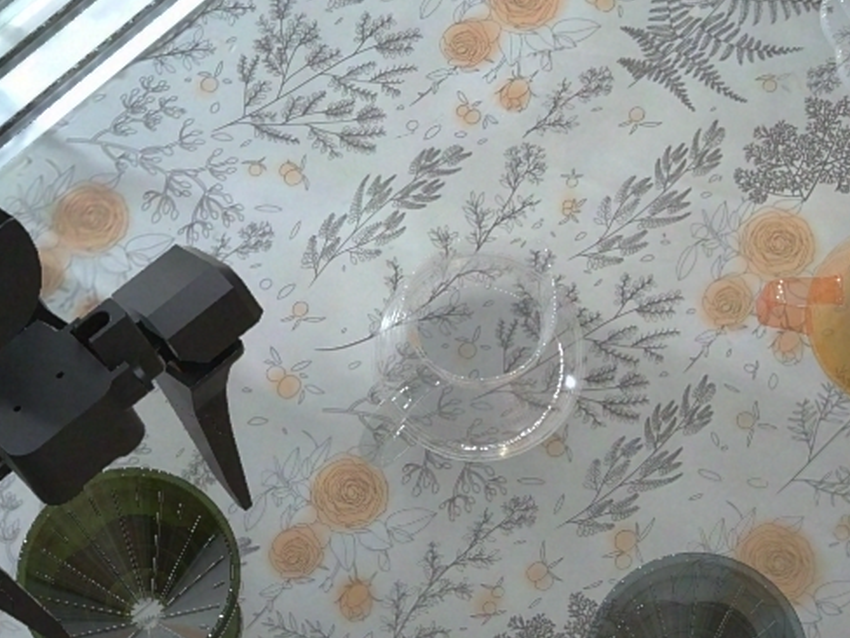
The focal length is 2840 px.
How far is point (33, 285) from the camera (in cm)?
99.6
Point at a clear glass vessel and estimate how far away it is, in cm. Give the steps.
Location: (471, 321)
Opposite edges: (471, 235), (471, 461)
Size in pixels = 461 − 235 = 226 px
Actual size ≈ 11.8 cm
Depth = focal length × actual size / size in pixels = 2840 × 11.8 / 226 = 148.3 cm
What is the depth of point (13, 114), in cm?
150.5
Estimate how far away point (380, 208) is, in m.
1.493
